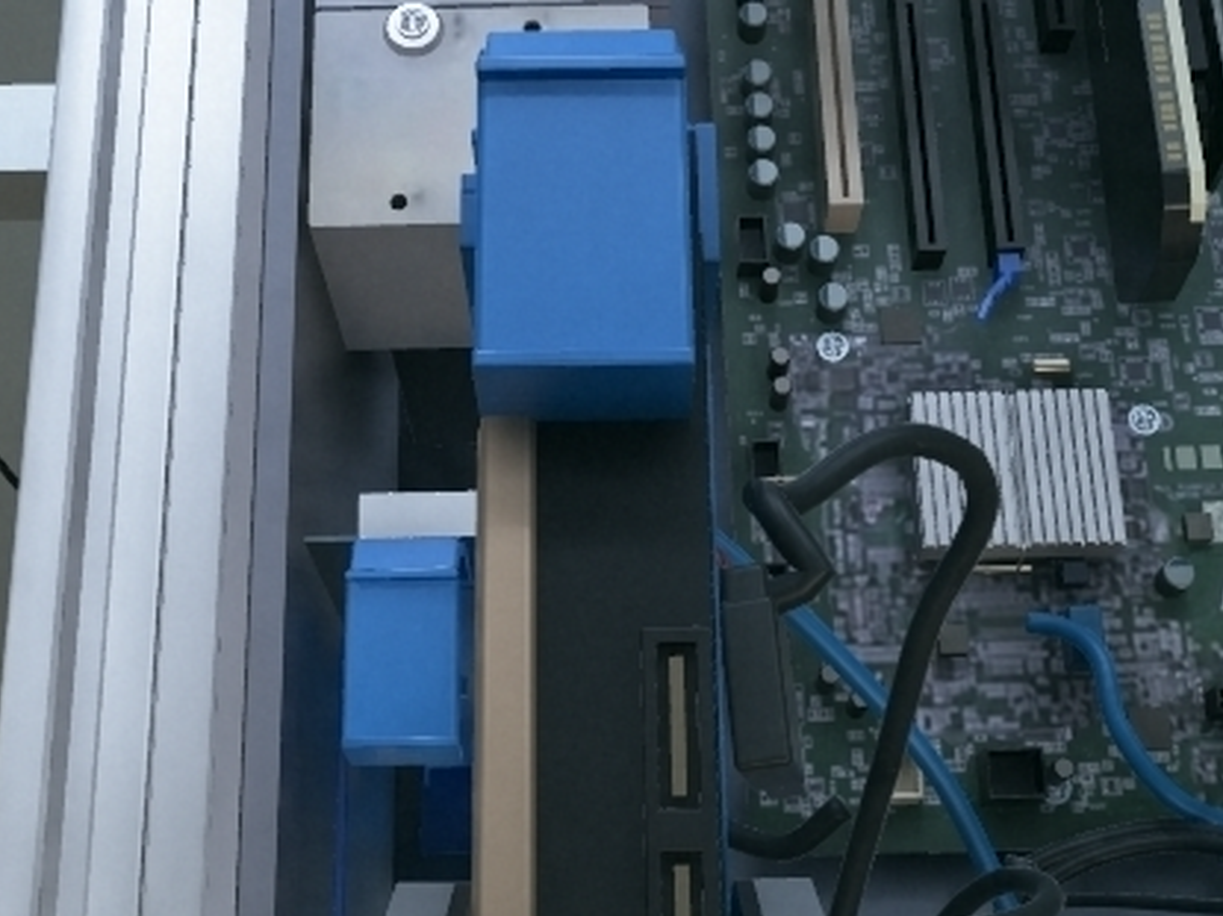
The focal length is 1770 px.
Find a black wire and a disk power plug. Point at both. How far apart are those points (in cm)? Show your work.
Black wire: pixel (962, 455), depth ≈ 25.3 cm
Disk power plug: pixel (779, 737), depth ≈ 21.9 cm
Difference across the image ≈ 4.8 cm
Depth difference = 25.3 - 21.9 = 3.4 cm
Straight-line distance = √(difference across the image² + depth difference²) = √(4.8² + 3.4²) = 5.9 cm
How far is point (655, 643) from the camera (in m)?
0.144
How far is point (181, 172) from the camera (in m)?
0.502
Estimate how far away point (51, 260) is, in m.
0.493
